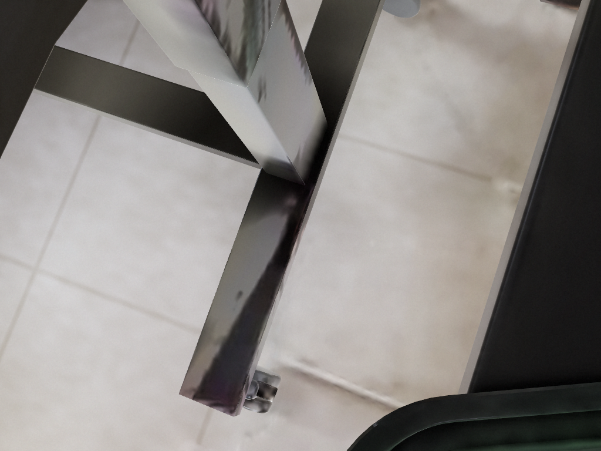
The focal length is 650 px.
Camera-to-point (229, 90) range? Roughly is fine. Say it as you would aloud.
Fifty centimetres.
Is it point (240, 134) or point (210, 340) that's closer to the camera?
Point (240, 134).
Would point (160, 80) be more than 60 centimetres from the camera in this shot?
Yes.
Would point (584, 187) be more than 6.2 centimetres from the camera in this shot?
Yes.
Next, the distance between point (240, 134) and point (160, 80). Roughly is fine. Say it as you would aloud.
Twenty-four centimetres.
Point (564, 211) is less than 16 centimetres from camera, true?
Yes.
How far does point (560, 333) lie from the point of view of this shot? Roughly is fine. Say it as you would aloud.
Nine centimetres.
